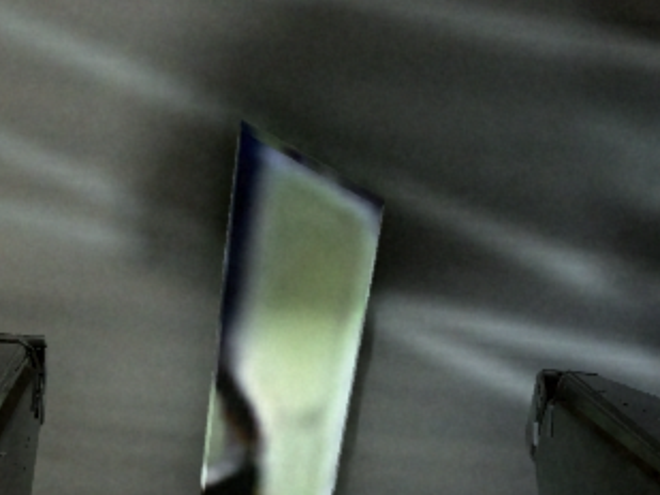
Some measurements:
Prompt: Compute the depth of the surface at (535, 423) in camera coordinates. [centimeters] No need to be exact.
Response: about 10cm

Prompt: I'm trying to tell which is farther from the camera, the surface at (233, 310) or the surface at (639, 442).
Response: the surface at (233, 310)

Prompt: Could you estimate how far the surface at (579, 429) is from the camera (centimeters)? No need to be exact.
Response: about 9cm

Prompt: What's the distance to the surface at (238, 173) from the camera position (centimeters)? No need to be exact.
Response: about 10cm

